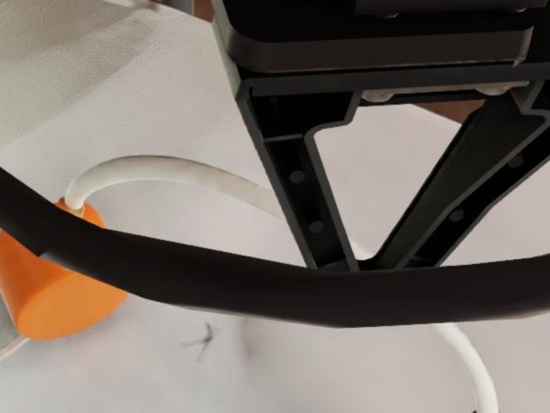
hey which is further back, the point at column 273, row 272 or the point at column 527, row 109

point at column 527, row 109

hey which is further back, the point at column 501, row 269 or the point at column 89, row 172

point at column 89, row 172

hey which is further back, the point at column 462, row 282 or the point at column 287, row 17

point at column 287, row 17

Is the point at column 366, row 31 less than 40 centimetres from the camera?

Yes.

